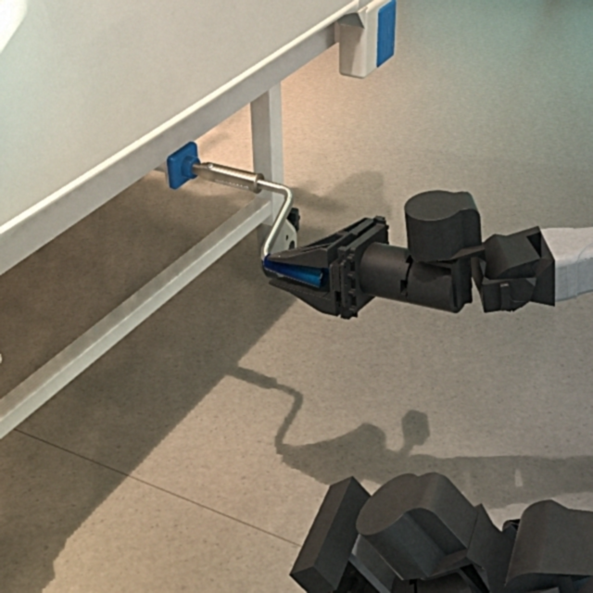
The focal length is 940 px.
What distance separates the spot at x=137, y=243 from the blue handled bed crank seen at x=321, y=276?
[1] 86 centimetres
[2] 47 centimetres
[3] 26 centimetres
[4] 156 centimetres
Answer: 1
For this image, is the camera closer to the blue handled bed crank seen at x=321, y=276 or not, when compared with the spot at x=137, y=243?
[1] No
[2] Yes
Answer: 2
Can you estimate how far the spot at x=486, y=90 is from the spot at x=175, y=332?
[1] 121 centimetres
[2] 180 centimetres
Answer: 1
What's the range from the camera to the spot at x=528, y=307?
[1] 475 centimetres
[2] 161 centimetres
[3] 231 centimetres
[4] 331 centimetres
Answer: 2
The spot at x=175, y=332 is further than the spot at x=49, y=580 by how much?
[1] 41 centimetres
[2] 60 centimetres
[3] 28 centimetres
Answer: 1
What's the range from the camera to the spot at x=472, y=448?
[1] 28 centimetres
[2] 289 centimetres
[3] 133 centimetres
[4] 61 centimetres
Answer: 3
